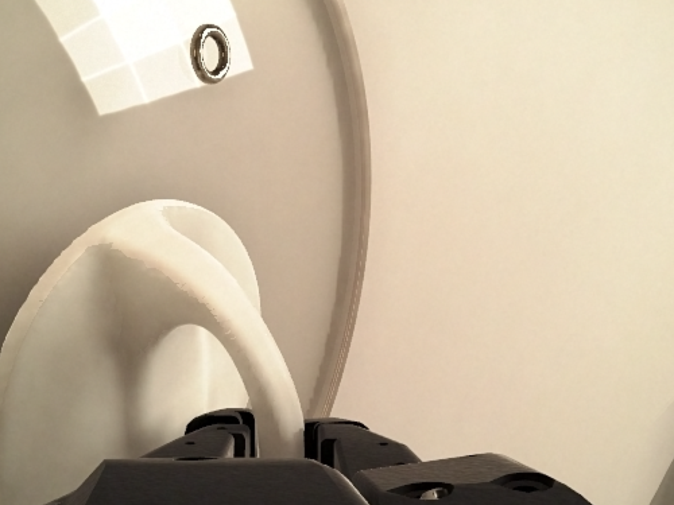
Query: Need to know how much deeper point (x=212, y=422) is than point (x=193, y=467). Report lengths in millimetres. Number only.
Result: 76
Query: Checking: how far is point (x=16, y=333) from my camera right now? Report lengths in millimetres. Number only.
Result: 166
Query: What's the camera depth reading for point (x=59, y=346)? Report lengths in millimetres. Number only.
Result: 169
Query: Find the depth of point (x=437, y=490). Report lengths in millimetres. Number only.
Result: 112
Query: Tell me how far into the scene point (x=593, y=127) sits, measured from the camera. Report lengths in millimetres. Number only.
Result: 400
